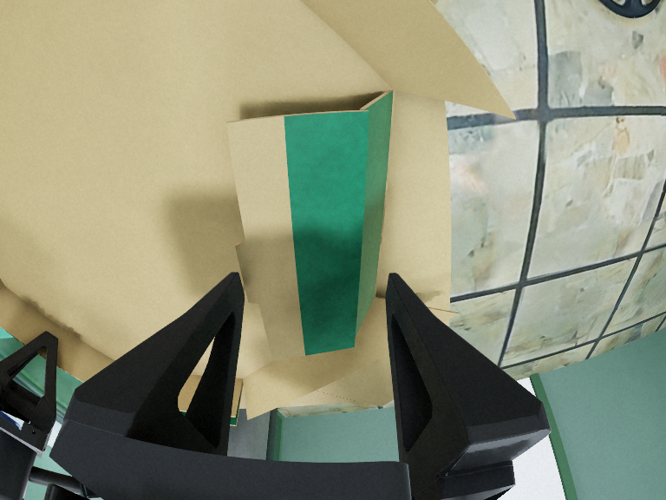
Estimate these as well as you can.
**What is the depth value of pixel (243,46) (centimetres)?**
~11.4 centimetres.

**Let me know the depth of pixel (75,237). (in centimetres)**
~16.9 centimetres.

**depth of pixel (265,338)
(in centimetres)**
~22.6 centimetres.

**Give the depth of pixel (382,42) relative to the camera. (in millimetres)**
~109 millimetres.

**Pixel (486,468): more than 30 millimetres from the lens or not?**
Yes.

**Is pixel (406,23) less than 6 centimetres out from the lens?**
No.

